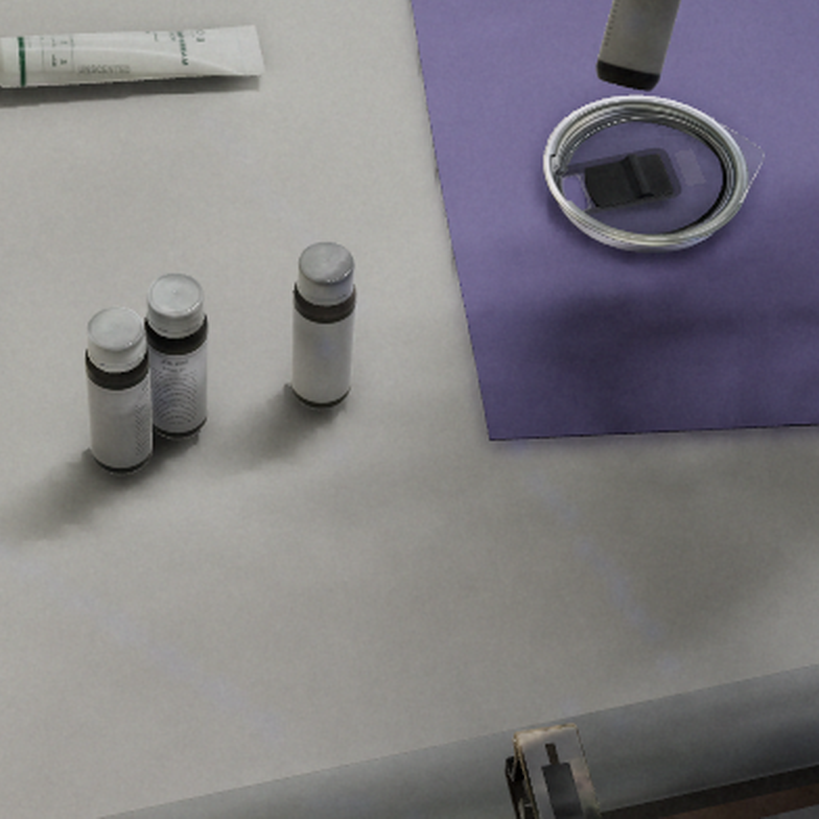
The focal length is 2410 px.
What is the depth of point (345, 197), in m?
1.026
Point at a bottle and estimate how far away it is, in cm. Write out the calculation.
Pixel: (640, 5)
Opposite edges: (610, 11), (672, 28)
Size in pixels = sqrt((672 - 610)^2 + (28 - 11)^2) = 64 px
Actual size ≈ 2.3 cm
Depth = focal length * actual size / size in pixels = 2410 * 2.3 / 64 = 86.6 cm
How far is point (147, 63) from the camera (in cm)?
105.9
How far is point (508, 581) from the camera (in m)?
0.901
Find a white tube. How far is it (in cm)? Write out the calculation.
Pixel: (78, 59)
Opposite edges: (19, 61), (260, 50)
Size in pixels = sqrt((260 - 19)^2 + (61 - 50)^2) = 241 px
Actual size ≈ 10.9 cm
Depth = focal length * actual size / size in pixels = 2410 * 10.9 / 241 = 109.0 cm
